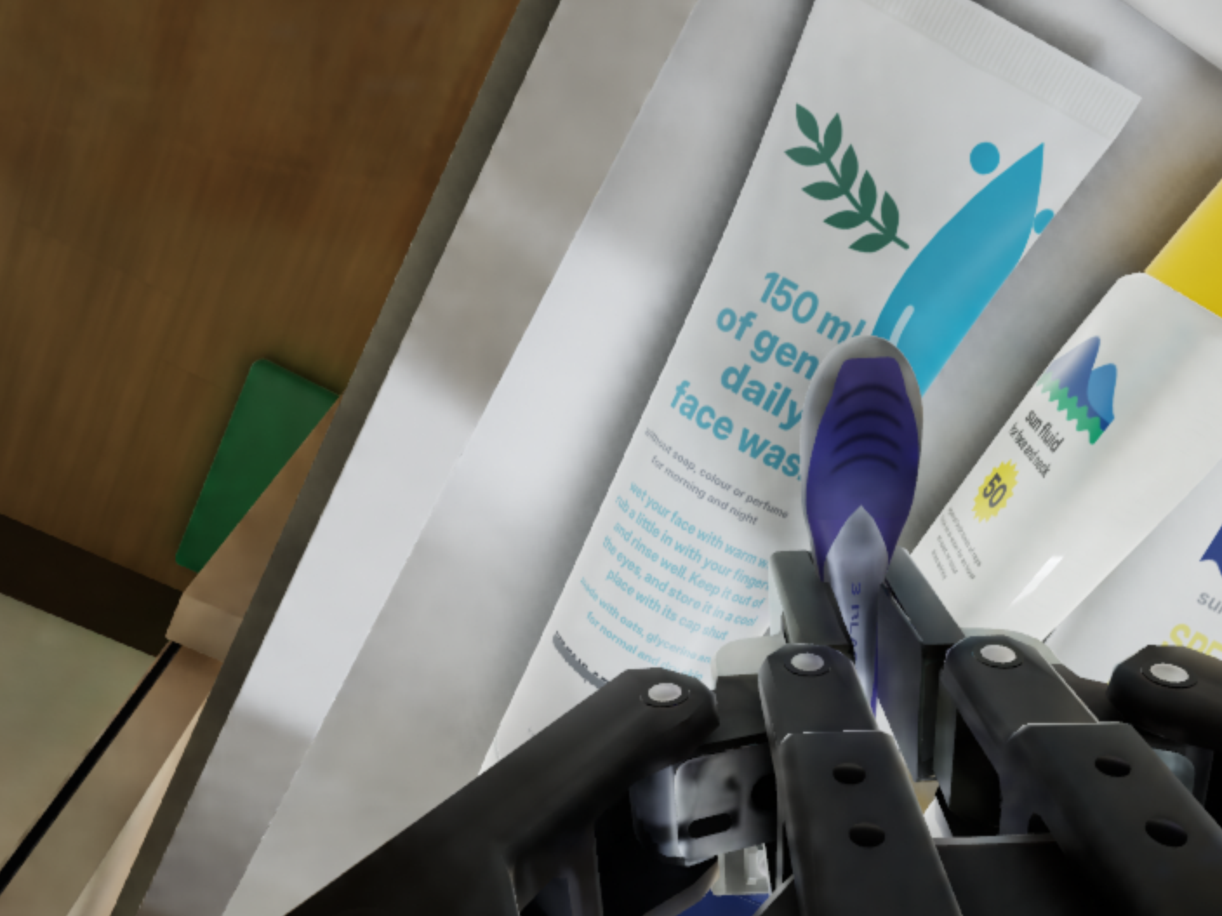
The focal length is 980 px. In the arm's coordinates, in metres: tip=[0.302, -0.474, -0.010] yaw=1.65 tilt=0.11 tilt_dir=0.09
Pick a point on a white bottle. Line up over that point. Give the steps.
White bottle: pixel (1073, 440)
Where the gripper would land: (813, 531)
Error right in the picture ≈ 0.046 m
Error up in the picture ≈ 0.019 m
Picture right, in the arm's axes = (cos(yaw), sin(yaw)) = (cos(1.65), sin(1.65)) = (-0.079, 0.997)
Picture up, in the arm's axes = (-sin(yaw), cos(yaw)) = (-0.997, -0.079)
Move = error right * picture right + error up * picture up = 0.046 * (-0.079, 0.997) + 0.019 * (-0.997, -0.079) = (-0.023, 0.044) m
New position = tip + move = (0.302, -0.474) + (-0.023, 0.044) = (0.279, -0.430) m
Distance to move = sqrt((-0.023)^2 + 0.044^2) = 0.050 m
Lined up before moving (within 0.02 m)? 0.050 >= 0.02, so no
